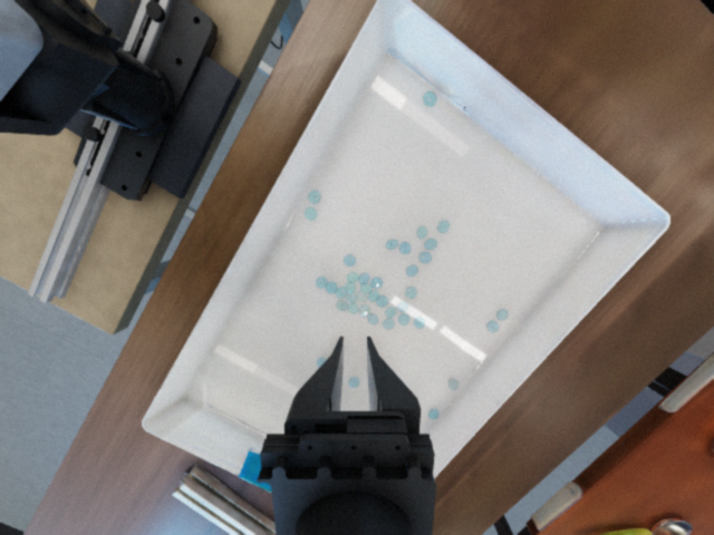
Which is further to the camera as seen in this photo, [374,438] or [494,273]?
[494,273]

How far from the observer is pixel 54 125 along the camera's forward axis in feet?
0.56

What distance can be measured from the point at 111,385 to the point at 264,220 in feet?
0.80

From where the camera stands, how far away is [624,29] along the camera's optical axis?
0.18 meters

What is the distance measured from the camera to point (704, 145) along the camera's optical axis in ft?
0.67

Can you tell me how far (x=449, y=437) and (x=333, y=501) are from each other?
17.3 centimetres

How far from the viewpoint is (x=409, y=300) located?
23.0 cm

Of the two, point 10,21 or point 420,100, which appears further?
point 420,100

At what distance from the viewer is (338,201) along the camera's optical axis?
0.21 m

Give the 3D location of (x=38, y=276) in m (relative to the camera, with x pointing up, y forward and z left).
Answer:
(-0.011, 0.289, 0.363)

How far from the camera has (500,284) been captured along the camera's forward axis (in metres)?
0.23

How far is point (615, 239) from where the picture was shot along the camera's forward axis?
20.5cm

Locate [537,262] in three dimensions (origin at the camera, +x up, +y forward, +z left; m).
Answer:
(0.004, 0.222, -0.158)

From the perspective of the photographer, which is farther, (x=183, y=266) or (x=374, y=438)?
(x=183, y=266)

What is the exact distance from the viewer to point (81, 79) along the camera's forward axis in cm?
15.8

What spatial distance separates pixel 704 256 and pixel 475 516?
13.79 inches

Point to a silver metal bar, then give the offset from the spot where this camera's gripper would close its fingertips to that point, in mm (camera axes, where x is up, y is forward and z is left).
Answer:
[239,513], offset (-202, 63, 125)

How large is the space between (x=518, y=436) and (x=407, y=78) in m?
0.36
